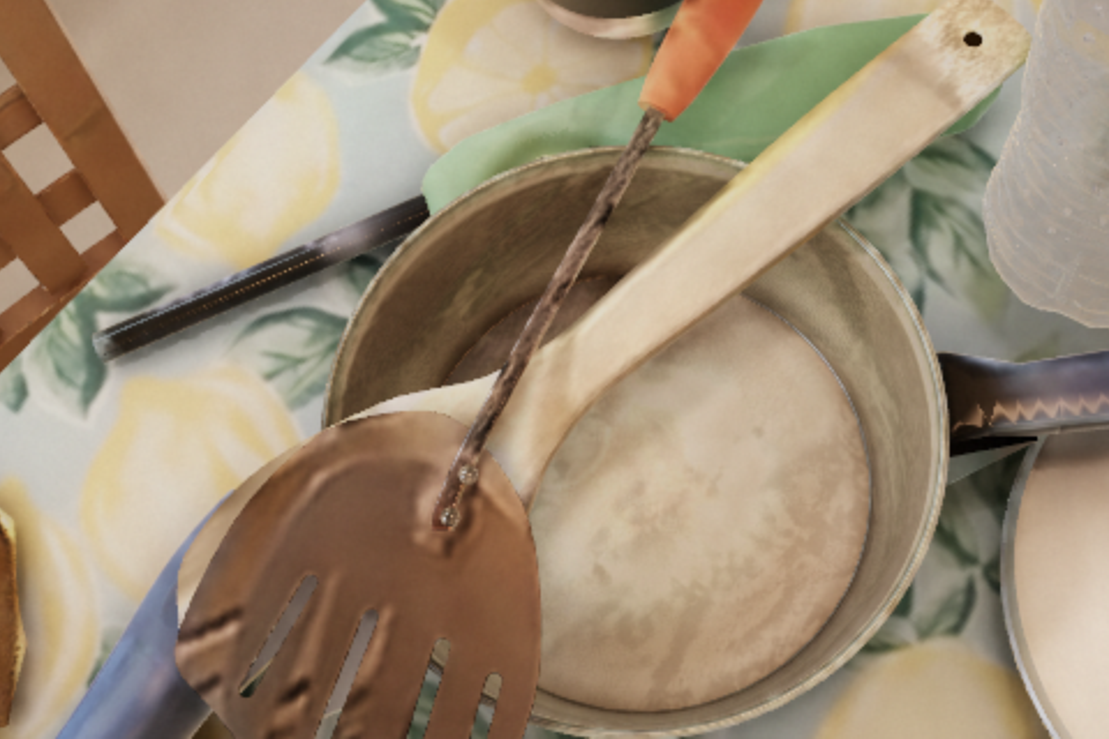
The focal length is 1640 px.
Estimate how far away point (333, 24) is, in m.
1.480
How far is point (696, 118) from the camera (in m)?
0.493
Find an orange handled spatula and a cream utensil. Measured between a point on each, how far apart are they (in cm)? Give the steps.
Orange handled spatula: pixel (345, 518), depth ≈ 41.3 cm
Cream utensil: pixel (551, 393), depth ≈ 42.2 cm
Offset across the image ≈ 6.1 cm
Depth offset = 42.2 - 41.3 = 0.9 cm
Distance = sqrt(offset across the image^2 + depth offset^2) = sqrt(6.1^2 + 0.9^2) = 6.2 cm
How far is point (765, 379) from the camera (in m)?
0.474
